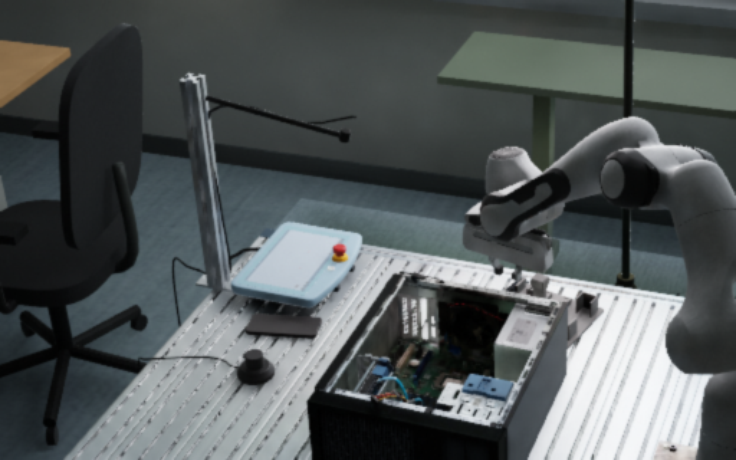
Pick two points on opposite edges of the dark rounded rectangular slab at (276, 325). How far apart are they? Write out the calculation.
Actual span ~ 15.3 cm
Endpoints: (248, 323), (318, 328)
Apparent span = sqrt((318 - 248)**2 + (328 - 323)**2) = 70 px
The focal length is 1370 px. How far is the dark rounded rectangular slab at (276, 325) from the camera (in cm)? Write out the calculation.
Depth = focal length * actual span / apparent span = 1370 * 15.3 / 70 = 299.4 cm
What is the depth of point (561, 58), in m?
4.21
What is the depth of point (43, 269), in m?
3.86
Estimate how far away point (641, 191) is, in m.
2.28
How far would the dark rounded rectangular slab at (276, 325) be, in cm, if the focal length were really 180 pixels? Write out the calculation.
Depth = focal length * actual span / apparent span = 180 * 15.3 / 70 = 39.3 cm
